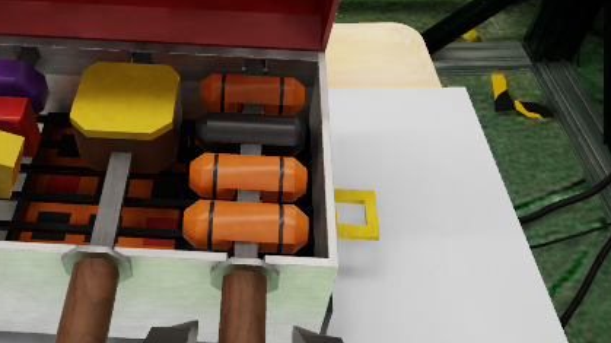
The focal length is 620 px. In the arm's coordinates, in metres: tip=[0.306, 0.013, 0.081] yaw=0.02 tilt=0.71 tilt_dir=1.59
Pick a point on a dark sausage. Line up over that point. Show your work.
Dark sausage: at (282, 130)
Spot straight below the gripper: (244, 335)
Error right in the picture ≈ 0.013 m
Error up in the picture ≈ 0.103 m
Picture right, in the arm's axes = (cos(yaw), sin(yaw)) = (cos(0.02), sin(0.02)) = (1.000, 0.020)
Picture up, in the arm's axes = (-sin(yaw), cos(yaw)) = (-0.020, 1.000)
Move = error right × picture right + error up × picture up = 0.013 × (1.000, 0.020) + 0.103 × (-0.020, 1.000) = (0.011, 0.103) m
Target = tip + move = (0.306, 0.013) + (0.011, 0.103) = (0.317, 0.116) m
Distance to move = √(0.011² + 0.103²) = 0.104 m
Already lined up (within 0.02 m)? 0.104 ≥ 0.02, so no
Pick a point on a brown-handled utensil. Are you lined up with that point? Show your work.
Brown-handled utensil: at (127, 121)
Spot straight below the gripper: (244, 335)
Error right in the picture ≈ -0.059 m
Error up in the picture ≈ 0.095 m
Picture right, in the arm's axes = (cos(yaw), sin(yaw)) = (cos(0.02), sin(0.02)) = (1.000, 0.020)
Picture up, in the arm's axes = (-sin(yaw), cos(yaw)) = (-0.020, 1.000)
Move = error right × picture right + error up × picture up = -0.059 × (1.000, 0.020) + 0.095 × (-0.020, 1.000) = (-0.061, 0.094) m
Target = tip + move = (0.306, 0.013) + (-0.061, 0.094) = (0.245, 0.107) m
Distance to move = √((-0.061)² + 0.094²) = 0.112 m
Lined up (within 0.02 m)? 0.112 ≥ 0.02, so no
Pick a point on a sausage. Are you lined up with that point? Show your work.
Sausage: at (212, 171)
Spot straight below the gripper: (244, 335)
Error right in the picture ≈ -0.018 m
Error up in the picture ≈ 0.075 m
Picture right, in the arm's axes = (cos(yaw), sin(yaw)) = (cos(0.02), sin(0.02)) = (1.000, 0.020)
Picture up, in the arm's axes = (-sin(yaw), cos(yaw)) = (-0.020, 1.000)
Move = error right × picture right + error up × picture up = -0.018 × (1.000, 0.020) + 0.075 × (-0.020, 1.000) = (-0.019, 0.075) m
Target = tip + move = (0.306, 0.013) + (-0.019, 0.075) = (0.287, 0.088) m
Distance to move = √((-0.019)² + 0.075²) = 0.077 m
Lined up (within 0.02 m)? 0.077 ≥ 0.02, so no
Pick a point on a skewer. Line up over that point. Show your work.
Skewer: at (242, 273)
Spot straight below the gripper: (244, 335)
Error right in the picture ≈ -0.002 m
Error up in the picture ≈ 0.025 m
Picture right, in the arm's axes = (cos(yaw), sin(yaw)) = (cos(0.02), sin(0.02)) = (1.000, 0.020)
Picture up, in the arm's axes = (-sin(yaw), cos(yaw)) = (-0.020, 1.000)
Move = error right × picture right + error up × picture up = -0.002 × (1.000, 0.020) + 0.025 × (-0.020, 1.000) = (-0.003, 0.025) m
Target = tip + move = (0.306, 0.013) + (-0.003, 0.025) = (0.303, 0.038) m
Distance to move = √((-0.003)² + 0.025²) = 0.025 m
Already lined up (within 0.02 m)? 0.025 ≥ 0.02, so no
